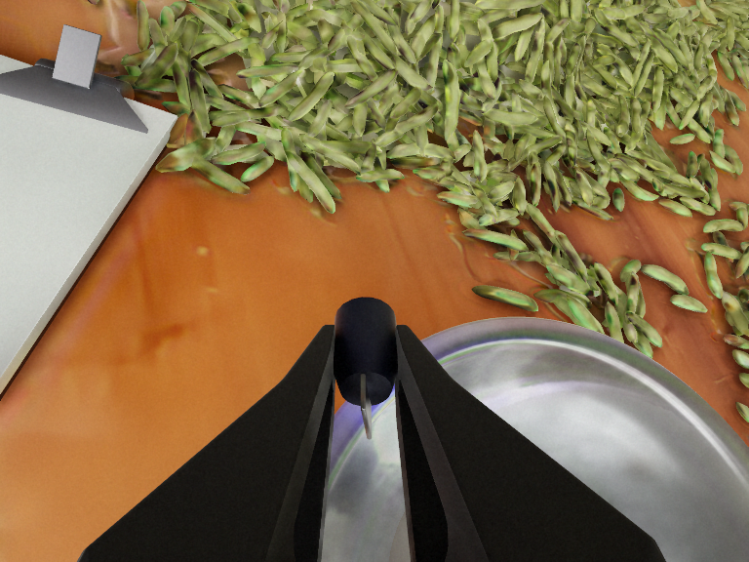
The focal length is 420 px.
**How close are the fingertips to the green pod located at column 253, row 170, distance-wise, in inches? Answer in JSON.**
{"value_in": 8.5}

